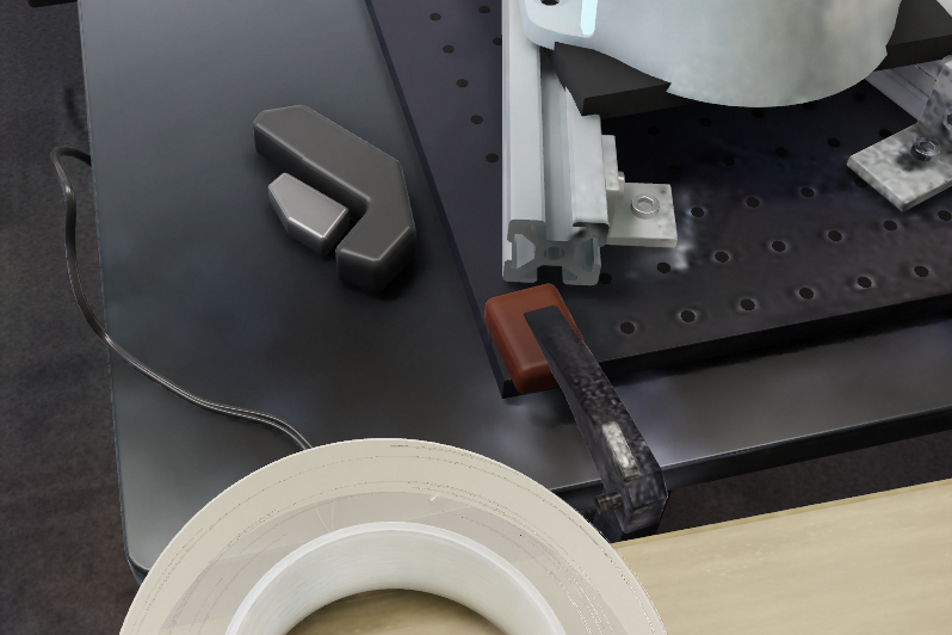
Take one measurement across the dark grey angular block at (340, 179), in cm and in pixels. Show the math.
Real span ≈ 5.5 cm
Edges: (291, 236), (372, 144)
Span in the image = √((372 - 291)² + (236 - 144)²) = 123 px
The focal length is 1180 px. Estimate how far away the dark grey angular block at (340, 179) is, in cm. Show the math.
Depth = focal length × real span / span in the image = 1180 × 5.5 / 123 = 52.8 cm
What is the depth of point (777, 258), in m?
0.485
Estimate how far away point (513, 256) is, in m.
0.473
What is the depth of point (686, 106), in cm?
54.5
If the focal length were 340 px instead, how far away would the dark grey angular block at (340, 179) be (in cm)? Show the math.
Depth = focal length × real span / span in the image = 340 × 5.5 / 123 = 15.2 cm
